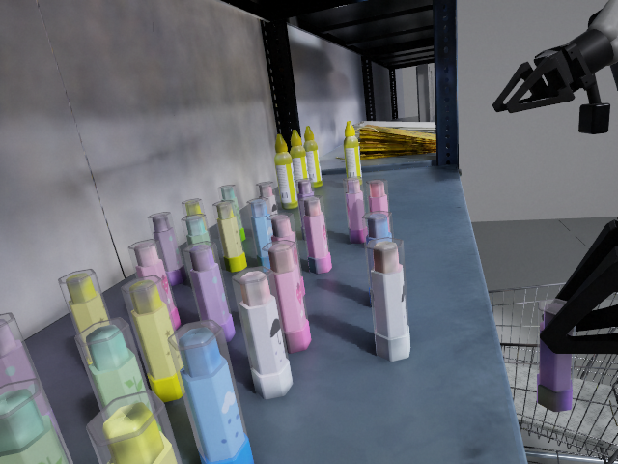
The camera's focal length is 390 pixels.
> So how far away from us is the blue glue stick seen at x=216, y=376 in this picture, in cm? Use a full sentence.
The distance from the camera to the blue glue stick seen at x=216, y=376 is 16.1 cm.
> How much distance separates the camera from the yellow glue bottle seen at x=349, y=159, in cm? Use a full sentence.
From where the picture was taken, the yellow glue bottle seen at x=349, y=159 is about 74.7 cm away.
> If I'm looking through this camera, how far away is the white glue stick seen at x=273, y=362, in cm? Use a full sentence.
The depth of the white glue stick seen at x=273, y=362 is 22.3 cm.
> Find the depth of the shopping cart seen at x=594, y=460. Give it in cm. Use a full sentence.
The estimated depth of the shopping cart seen at x=594, y=460 from the camera is 136.6 cm.
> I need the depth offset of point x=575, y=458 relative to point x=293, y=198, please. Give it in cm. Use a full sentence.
Point x=575, y=458 sits deeper in the scene than point x=293, y=198, by 72.4 cm.
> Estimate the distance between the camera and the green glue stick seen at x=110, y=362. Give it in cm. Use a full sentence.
As far as I can tell, the green glue stick seen at x=110, y=362 is 17.3 cm from the camera.
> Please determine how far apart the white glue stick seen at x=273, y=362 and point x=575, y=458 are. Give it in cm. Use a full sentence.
The direct distance between the white glue stick seen at x=273, y=362 and point x=575, y=458 works out to 166.4 cm.
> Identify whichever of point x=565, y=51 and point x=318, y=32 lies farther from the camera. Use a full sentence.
Of point x=565, y=51 and point x=318, y=32, the more remote from the camera is point x=318, y=32.
